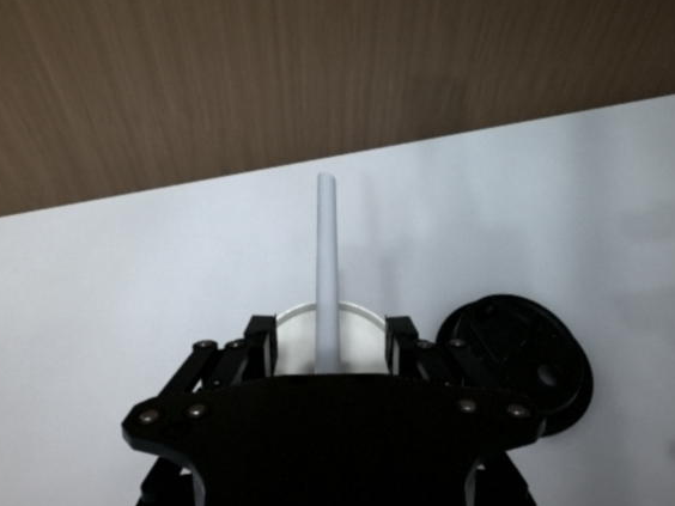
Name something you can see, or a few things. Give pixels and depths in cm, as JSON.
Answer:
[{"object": "white straw", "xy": [326, 262], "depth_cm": 20.5}]

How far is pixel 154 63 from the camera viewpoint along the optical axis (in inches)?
12.77

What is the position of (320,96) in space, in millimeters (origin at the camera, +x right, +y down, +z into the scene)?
(-14, -125, 382)

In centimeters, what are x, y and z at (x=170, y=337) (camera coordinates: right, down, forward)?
(-10.3, 5.3, 29.5)

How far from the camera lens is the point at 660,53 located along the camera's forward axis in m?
0.46

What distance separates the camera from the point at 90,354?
285mm

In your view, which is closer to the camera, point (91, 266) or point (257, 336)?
point (257, 336)

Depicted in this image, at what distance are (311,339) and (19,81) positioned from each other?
268 millimetres

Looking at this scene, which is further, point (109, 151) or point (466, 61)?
point (466, 61)

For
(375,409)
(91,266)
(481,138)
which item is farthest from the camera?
(481,138)

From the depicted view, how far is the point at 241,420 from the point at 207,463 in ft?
0.05

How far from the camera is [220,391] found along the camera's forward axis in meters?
0.11

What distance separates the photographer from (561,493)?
0.784 ft

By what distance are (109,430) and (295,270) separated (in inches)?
5.79

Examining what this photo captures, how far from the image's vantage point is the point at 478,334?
27.2 centimetres

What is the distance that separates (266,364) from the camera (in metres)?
0.15

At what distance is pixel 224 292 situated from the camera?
31.9 centimetres

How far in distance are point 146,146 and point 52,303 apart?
0.13 m
